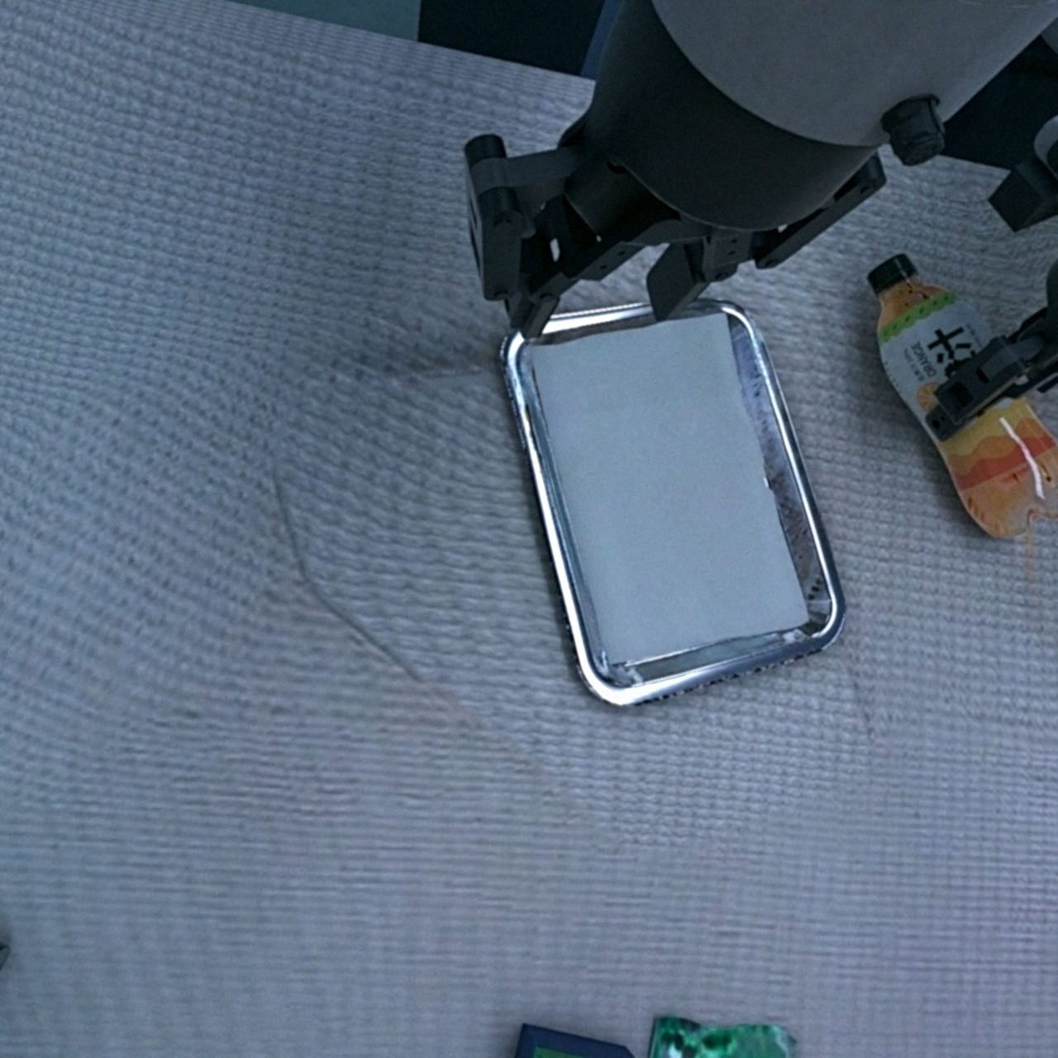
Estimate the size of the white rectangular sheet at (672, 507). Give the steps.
Physical size ≈ 21.7 cm
Endpoints: (626, 329), (708, 642)
Apparent size = √((708 - 626)² + (642 - 329)²) = 324 px
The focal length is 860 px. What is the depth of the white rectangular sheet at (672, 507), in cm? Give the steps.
Depth = focal length · physical size / apparent size = 860 · 21.7 / 324 = 57.6 cm
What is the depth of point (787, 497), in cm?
58.5
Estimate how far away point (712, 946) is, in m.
0.519
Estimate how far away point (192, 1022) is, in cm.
45.9
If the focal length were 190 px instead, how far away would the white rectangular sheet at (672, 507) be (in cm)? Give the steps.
Depth = focal length · physical size / apparent size = 190 · 21.7 / 324 = 12.7 cm
